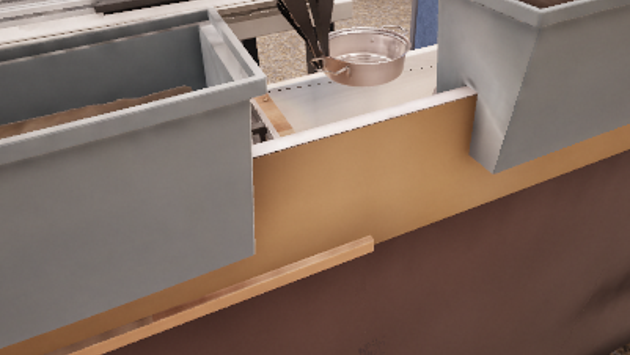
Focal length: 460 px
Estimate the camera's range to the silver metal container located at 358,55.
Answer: 20.6 inches
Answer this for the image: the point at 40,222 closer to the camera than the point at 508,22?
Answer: yes
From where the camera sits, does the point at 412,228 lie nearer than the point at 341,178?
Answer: no
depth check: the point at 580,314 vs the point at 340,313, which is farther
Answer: the point at 580,314
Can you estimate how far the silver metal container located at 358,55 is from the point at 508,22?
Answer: 11.5 inches
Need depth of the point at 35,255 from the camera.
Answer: 7.5 inches
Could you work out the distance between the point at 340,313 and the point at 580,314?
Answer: 16.6 inches
